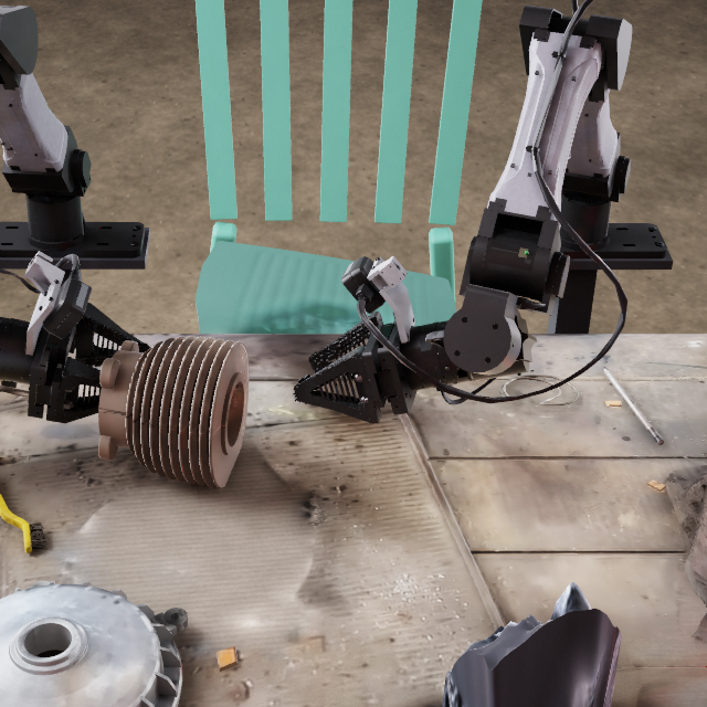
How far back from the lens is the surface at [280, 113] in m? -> About 2.04 m
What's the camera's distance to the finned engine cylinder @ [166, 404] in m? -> About 1.21 m
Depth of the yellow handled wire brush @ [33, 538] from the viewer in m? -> About 1.19 m
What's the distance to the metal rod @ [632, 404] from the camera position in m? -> About 1.39 m
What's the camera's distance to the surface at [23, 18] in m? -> About 1.29 m
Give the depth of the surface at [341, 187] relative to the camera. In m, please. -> About 2.08 m
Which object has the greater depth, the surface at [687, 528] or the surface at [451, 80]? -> The surface at [451, 80]
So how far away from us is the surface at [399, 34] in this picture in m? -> About 2.00 m
